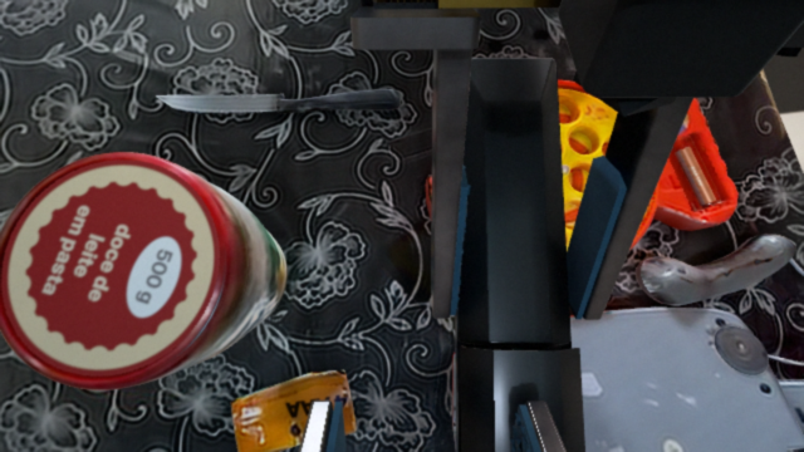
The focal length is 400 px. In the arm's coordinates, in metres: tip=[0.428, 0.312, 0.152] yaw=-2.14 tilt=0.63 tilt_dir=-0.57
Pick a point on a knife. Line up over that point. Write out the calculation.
Knife: at (373, 96)
Where the gripper would land: (412, 347)
Offset right in the picture ≈ -0.031 m
Offset up in the picture ≈ 0.193 m
Picture right, in the arm's axes = (cos(yaw), sin(yaw)) = (cos(-2.14), sin(-2.14)) = (-0.539, -0.842)
Picture up, in the arm's axes = (-sin(yaw), cos(yaw)) = (0.842, -0.539)
Move = offset right · picture right + offset up · picture up = -0.031 · (-0.539, -0.842) + 0.193 · (0.842, -0.539) = (0.179, -0.078) m
New position = tip + move = (0.428, 0.312) + (0.179, -0.078) = (0.607, 0.234) m
Length of the move = √(0.179² + (-0.078)²) = 0.195 m
Already lined up (within 0.02 m)? 0.195 ≥ 0.02, so no
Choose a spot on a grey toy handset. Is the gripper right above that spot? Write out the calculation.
Grey toy handset: at (724, 280)
Where the gripper would land: (412, 347)
Offset right in the picture ≈ 0.210 m
Offset up in the picture ≈ 0.049 m
Picture right, in the arm's axes = (cos(yaw), sin(yaw)) = (cos(-2.14), sin(-2.14)) = (-0.539, -0.842)
Picture up, in the arm's axes = (-sin(yaw), cos(yaw)) = (0.842, -0.539)
Move = offset right · picture right + offset up · picture up = 0.210 · (-0.539, -0.842) + 0.049 · (0.842, -0.539) = (-0.072, -0.203) m
New position = tip + move = (0.428, 0.312) + (-0.072, -0.203) = (0.356, 0.109) m
Length of the move = √((-0.072)² + (-0.203)²) = 0.215 m
Lined up (within 0.02 m)? 0.215 ≥ 0.02, so no
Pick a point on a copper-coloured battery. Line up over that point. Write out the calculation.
Copper-coloured battery: at (689, 165)
Where the gripper would land: (412, 347)
Offset right in the picture ≈ 0.198 m
Offset up in the picture ≈ 0.132 m
Picture right, in the arm's axes = (cos(yaw), sin(yaw)) = (cos(-2.14), sin(-2.14)) = (-0.539, -0.842)
Picture up, in the arm's axes = (-sin(yaw), cos(yaw)) = (0.842, -0.539)
Move = offset right · picture right + offset up · picture up = 0.198 · (-0.539, -0.842) + 0.132 · (0.842, -0.539) = (0.004, -0.238) m
New position = tip + move = (0.428, 0.312) + (0.004, -0.238) = (0.432, 0.074) m
Length of the move = √(0.004² + (-0.238)²) = 0.238 m
Already lined up (within 0.02 m)? 0.238 ≥ 0.02, so no
